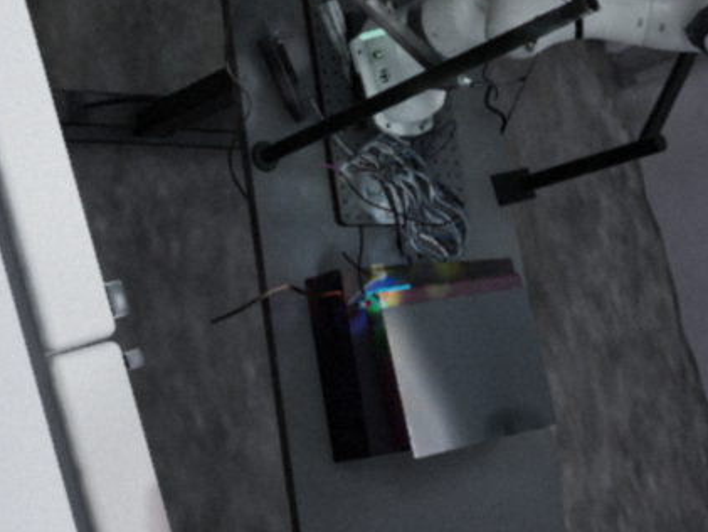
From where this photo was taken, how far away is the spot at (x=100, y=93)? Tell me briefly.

Maybe 3.20 m.

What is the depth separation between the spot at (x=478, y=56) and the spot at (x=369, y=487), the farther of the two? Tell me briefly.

Just about 0.39 m.

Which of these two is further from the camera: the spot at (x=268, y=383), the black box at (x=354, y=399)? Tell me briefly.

The spot at (x=268, y=383) is more distant.

